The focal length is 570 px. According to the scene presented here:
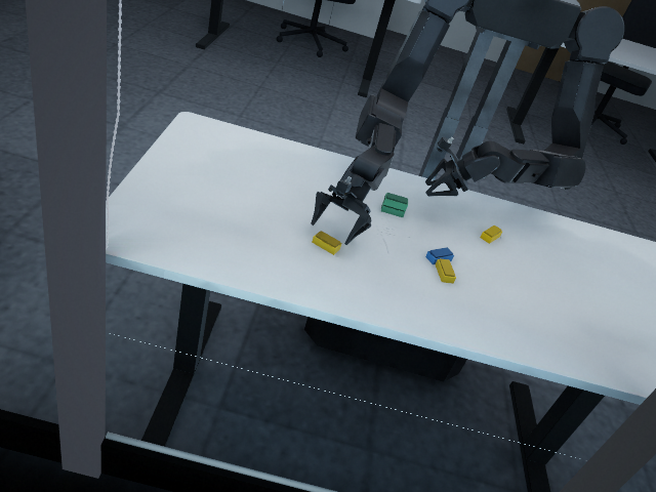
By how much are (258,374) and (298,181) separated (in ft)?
2.441

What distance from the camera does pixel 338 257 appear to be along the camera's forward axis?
1.344 metres

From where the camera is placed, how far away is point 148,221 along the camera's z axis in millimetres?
1280

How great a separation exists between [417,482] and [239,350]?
0.739 metres

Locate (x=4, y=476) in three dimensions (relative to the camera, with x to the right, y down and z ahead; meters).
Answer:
(-0.850, 0.605, 1.496)

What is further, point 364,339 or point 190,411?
point 364,339

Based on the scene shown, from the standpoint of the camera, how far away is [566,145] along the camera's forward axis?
160.4cm

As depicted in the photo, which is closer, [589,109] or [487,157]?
[487,157]

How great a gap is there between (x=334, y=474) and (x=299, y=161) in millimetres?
947

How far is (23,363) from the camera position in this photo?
176.8 cm

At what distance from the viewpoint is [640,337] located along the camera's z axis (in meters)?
1.383

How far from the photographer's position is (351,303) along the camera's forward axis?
1.228 m

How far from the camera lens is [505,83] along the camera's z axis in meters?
1.697

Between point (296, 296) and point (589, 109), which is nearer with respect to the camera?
point (296, 296)

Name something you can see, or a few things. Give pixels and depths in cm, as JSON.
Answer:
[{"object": "yellow brick", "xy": [333, 246], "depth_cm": 133.9}]

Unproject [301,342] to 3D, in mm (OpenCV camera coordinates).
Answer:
(-97, 359, 2111)

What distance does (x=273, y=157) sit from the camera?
5.371ft

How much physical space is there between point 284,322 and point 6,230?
1.133m
